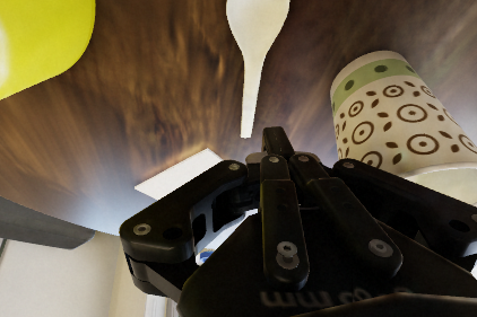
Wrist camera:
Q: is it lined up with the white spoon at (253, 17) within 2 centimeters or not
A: no
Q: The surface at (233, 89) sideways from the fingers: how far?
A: Around 1.8 centimeters left.
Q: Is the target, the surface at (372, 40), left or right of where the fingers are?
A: Easy: right.
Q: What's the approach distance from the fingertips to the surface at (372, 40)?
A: I'd say 6.6 centimeters.
